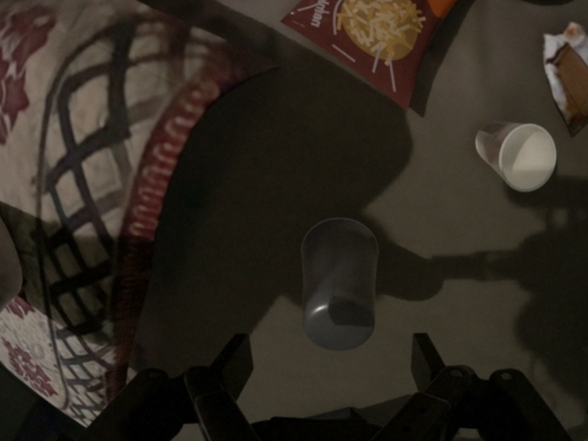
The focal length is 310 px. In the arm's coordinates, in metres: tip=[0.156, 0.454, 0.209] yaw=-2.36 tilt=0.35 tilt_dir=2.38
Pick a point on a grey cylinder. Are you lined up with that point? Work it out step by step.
Grey cylinder: at (334, 275)
Going straight down, the gripper lands at: (336, 233)
Error right in the image ≈ 0.000 m
Error up in the image ≈ -0.006 m
Image right, in the arm's axes = (cos(yaw), sin(yaw)) = (cos(-2.36), sin(-2.36)) = (-0.710, -0.704)
Image up, in the arm's axes = (-sin(yaw), cos(yaw)) = (0.704, -0.710)
Move = error right · image right + error up · image up = 0.000 · (-0.710, -0.704) + (-0.006) · (0.704, -0.710) = (-0.004, 0.004) m
Target = tip + move = (0.156, 0.454) + (-0.004, 0.004) = (0.152, 0.458) m
Distance to move = √((-0.004)² + 0.004²) = 0.006 m
Lined up (within 0.02 m)? 0.006 < 0.02, so yes
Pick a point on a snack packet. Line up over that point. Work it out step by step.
Snack packet: at (387, 35)
Going straight down, the gripper lands at: (336, 233)
Error right in the image ≈ 0.041 m
Error up in the image ≈ 0.162 m
Image right, in the arm's axes = (cos(yaw), sin(yaw)) = (cos(-2.36), sin(-2.36)) = (-0.710, -0.704)
Image up, in the arm's axes = (-sin(yaw), cos(yaw)) = (0.704, -0.710)
Move = error right · image right + error up · image up = 0.041 · (-0.710, -0.704) + 0.162 · (0.704, -0.710) = (0.085, -0.144) m
Target = tip + move = (0.156, 0.454) + (0.085, -0.144) = (0.241, 0.310) m
Distance to move = √(0.085² + (-0.144)²) = 0.167 m
Already lined up (within 0.02 m)? 0.167 ≥ 0.02, so no
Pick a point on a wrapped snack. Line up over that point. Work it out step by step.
Wrapped snack: at (575, 61)
Going straight down, the gripper lands at: (336, 233)
Error right in the image ≈ 0.210 m
Error up in the image ≈ 0.171 m
Image right, in the arm's axes = (cos(yaw), sin(yaw)) = (cos(-2.36), sin(-2.36)) = (-0.710, -0.704)
Image up, in the arm's axes = (-sin(yaw), cos(yaw)) = (0.704, -0.710)
Move = error right · image right + error up · image up = 0.210 · (-0.710, -0.704) + 0.171 · (0.704, -0.710) = (-0.029, -0.269) m
Target = tip + move = (0.156, 0.454) + (-0.029, -0.269) = (0.127, 0.185) m
Distance to move = √((-0.029)² + (-0.269)²) = 0.271 m
Already lined up (within 0.02 m)? 0.271 ≥ 0.02, so no
